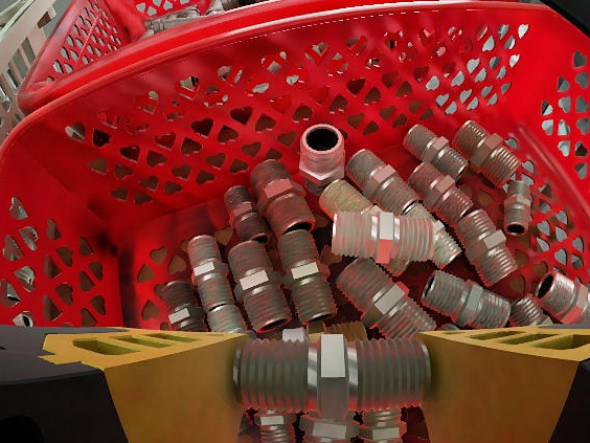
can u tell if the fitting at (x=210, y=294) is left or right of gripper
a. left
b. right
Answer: a
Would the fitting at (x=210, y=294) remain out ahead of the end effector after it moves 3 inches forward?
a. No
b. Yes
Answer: a
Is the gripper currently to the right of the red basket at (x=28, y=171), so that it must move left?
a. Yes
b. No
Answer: a
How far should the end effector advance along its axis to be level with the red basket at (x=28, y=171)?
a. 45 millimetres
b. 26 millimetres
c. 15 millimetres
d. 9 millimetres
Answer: b
